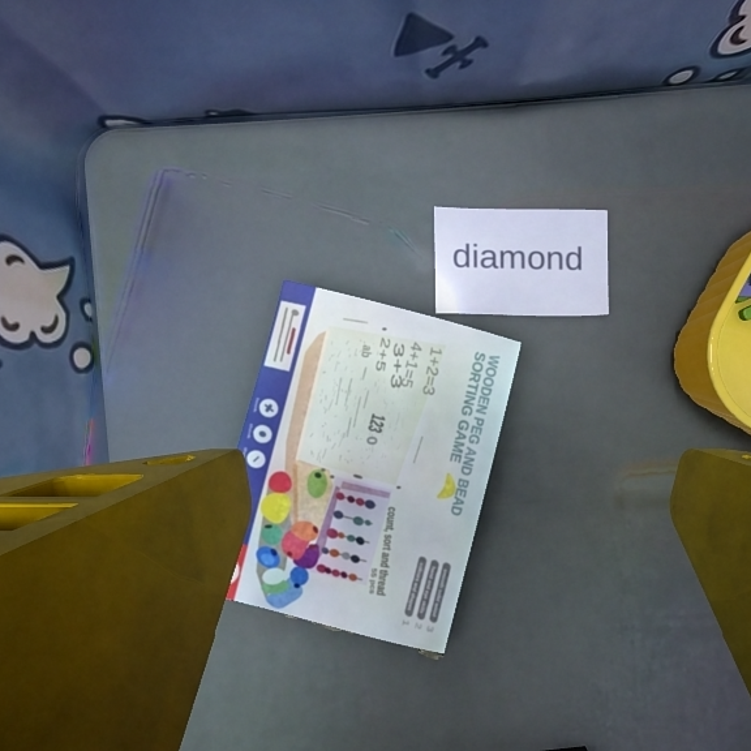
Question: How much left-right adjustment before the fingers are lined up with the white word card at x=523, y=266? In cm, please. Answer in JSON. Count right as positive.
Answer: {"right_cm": 6.8}

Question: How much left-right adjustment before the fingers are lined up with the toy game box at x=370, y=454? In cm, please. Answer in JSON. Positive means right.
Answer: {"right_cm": -3.8}

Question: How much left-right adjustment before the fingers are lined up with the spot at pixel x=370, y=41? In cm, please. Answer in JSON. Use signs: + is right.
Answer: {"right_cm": -3.5}

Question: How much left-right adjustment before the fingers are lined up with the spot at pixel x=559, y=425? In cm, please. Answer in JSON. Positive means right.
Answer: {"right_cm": 9.5}

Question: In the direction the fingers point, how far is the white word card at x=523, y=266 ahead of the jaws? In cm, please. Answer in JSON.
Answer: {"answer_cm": 28.1}

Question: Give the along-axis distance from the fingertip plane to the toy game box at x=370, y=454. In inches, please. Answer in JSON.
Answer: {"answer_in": 7.9}

